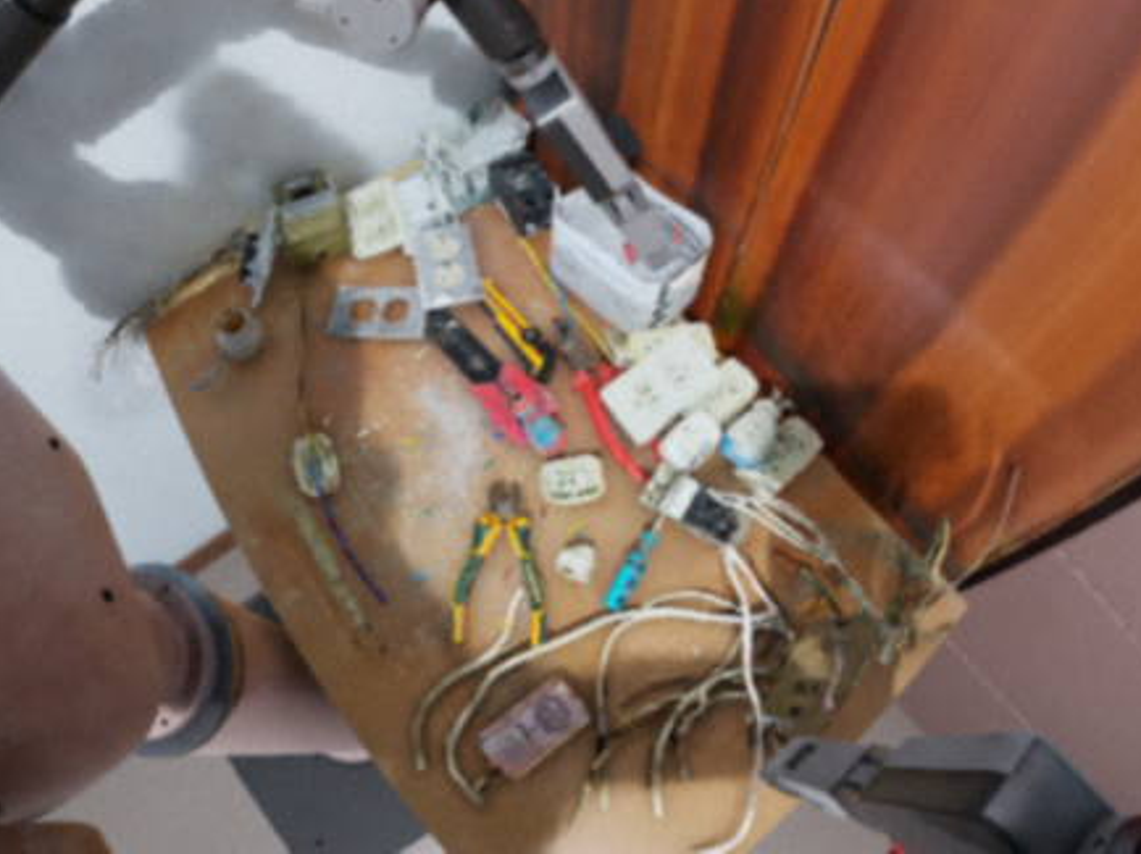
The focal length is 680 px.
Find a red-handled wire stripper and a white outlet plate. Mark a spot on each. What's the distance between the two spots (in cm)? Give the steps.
Red-handled wire stripper: pixel (461, 350), depth ≈ 71.6 cm
White outlet plate: pixel (666, 366), depth ≈ 69.1 cm
Offset across the image ≈ 21.8 cm
Depth offset = 71.6 - 69.1 = 2.5 cm
Total distance = √(offset across the image² + depth offset²) = √(21.8² + 2.5²) = 21.9 cm
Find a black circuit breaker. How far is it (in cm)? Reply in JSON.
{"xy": [535, 193], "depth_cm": 77.6}
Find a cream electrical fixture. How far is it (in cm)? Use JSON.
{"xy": [372, 219], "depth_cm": 78.4}
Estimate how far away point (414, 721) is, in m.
0.510
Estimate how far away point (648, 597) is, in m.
0.602
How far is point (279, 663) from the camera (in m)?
0.531
